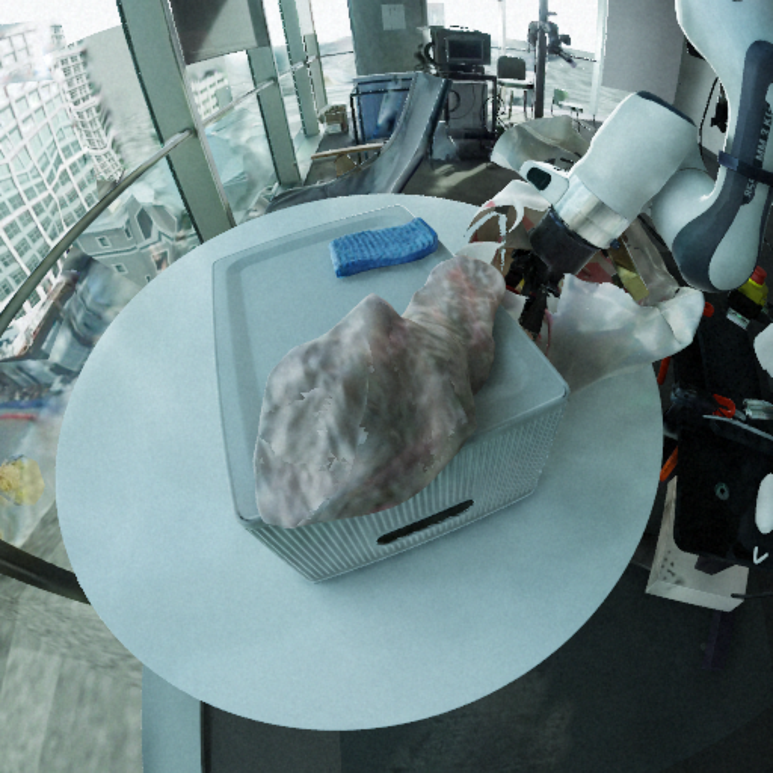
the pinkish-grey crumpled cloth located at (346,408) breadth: 11 cm
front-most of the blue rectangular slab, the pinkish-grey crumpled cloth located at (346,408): the pinkish-grey crumpled cloth
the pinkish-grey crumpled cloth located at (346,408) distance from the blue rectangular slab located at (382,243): 25 cm
